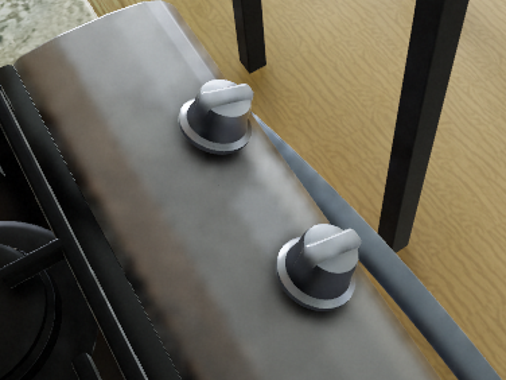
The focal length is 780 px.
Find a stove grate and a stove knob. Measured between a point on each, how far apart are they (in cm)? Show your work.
Stove grate: pixel (31, 264), depth ~ 43.1 cm
Stove knob: pixel (307, 270), depth ~ 43.4 cm
Offset in the image plane ~ 15.2 cm
Depth offset = 43.4 - 43.1 = 0.3 cm
Distance = sqrt(offset in the image plane**2 + depth offset**2) = sqrt(15.2**2 + 0.3**2) = 15.2 cm
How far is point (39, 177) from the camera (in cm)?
46.1
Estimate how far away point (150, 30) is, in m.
0.565
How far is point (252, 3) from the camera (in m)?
1.508
